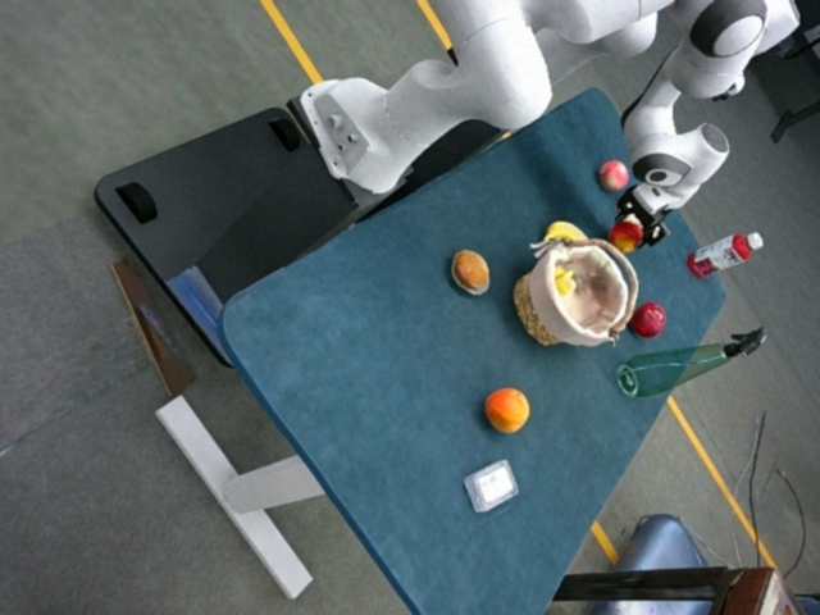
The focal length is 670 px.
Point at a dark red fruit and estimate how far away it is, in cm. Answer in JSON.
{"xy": [651, 319], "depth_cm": 151.8}
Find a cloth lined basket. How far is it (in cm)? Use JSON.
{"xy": [554, 314], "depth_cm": 122.4}
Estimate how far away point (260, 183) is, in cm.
195.3
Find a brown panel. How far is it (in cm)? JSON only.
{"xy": [178, 369], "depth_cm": 169.6}
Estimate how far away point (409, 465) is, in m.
1.048
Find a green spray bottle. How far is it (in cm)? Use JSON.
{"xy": [637, 379], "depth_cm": 140.6}
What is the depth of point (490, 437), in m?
1.172
